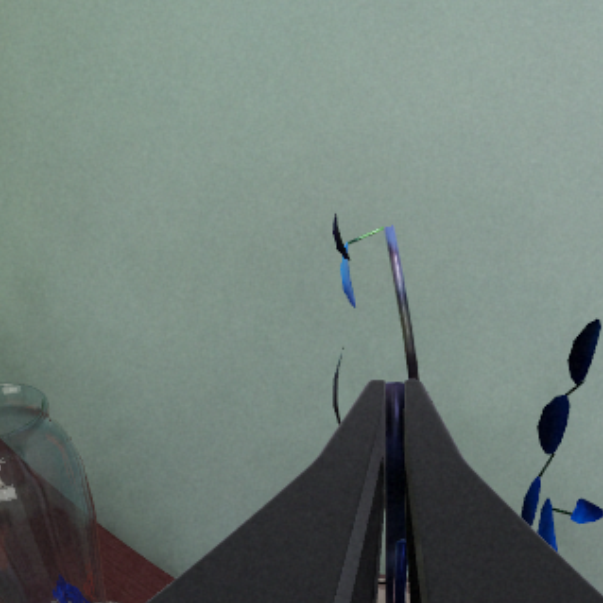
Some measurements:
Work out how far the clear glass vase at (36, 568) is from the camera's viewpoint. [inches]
11.0
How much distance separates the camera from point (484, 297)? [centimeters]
21.3
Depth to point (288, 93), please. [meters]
0.248
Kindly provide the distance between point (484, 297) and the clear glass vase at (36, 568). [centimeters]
28.9
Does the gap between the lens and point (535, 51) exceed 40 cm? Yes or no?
No
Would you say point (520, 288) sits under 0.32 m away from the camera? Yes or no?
Yes
